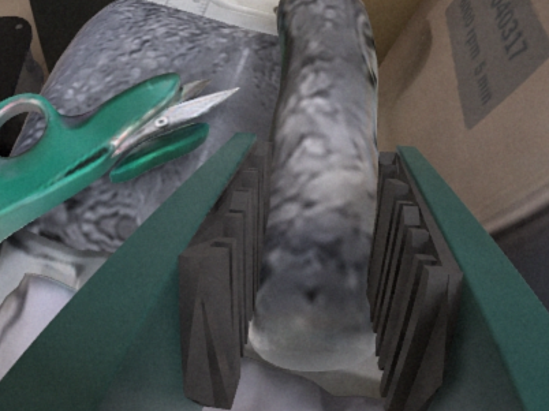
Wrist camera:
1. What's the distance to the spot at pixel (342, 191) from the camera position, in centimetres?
I'd say 7.9 cm.
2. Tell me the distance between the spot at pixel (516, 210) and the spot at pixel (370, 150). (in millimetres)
36 mm
